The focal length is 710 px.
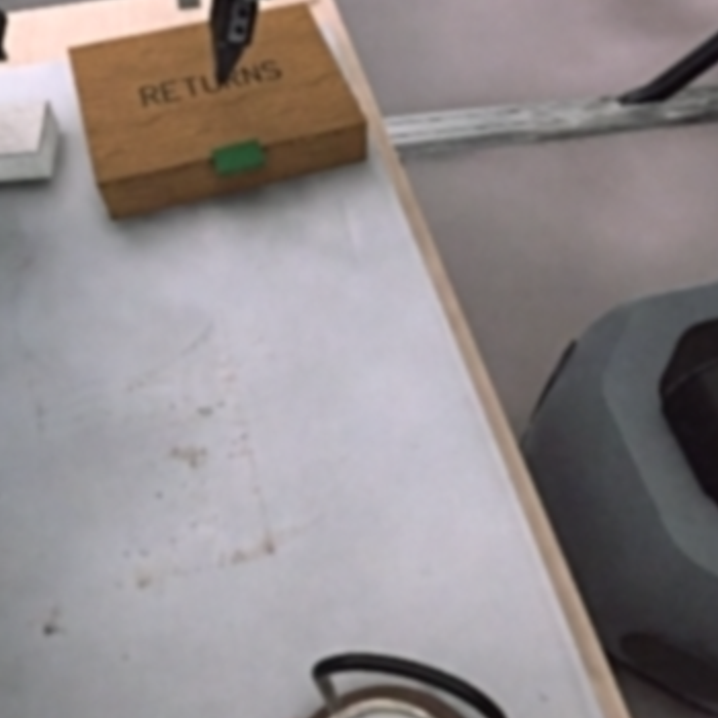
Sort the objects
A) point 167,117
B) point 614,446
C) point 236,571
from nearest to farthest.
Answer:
1. point 236,571
2. point 167,117
3. point 614,446

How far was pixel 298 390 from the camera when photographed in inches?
17.40

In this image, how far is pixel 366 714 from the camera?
0.222m

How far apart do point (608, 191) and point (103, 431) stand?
1.249 m

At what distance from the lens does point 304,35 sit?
1.907 feet

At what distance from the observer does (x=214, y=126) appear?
522mm

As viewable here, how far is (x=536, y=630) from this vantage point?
357 mm

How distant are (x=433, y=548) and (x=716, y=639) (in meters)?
0.520

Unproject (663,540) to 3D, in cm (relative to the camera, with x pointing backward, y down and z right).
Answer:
(-73.8, 19.4, 32.5)

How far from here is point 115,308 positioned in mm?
481

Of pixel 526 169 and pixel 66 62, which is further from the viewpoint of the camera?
pixel 526 169

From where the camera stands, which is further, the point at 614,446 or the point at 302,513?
the point at 614,446

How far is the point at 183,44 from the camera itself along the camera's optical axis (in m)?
0.577

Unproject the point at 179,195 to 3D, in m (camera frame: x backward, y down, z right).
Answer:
(-0.523, -0.117, -0.130)

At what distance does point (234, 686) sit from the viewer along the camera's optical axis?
34.7 cm

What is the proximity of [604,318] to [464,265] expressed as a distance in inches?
16.77

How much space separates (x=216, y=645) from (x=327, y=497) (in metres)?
0.097

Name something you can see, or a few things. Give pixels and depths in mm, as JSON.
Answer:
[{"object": "box", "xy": [284, 89], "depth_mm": 545}]
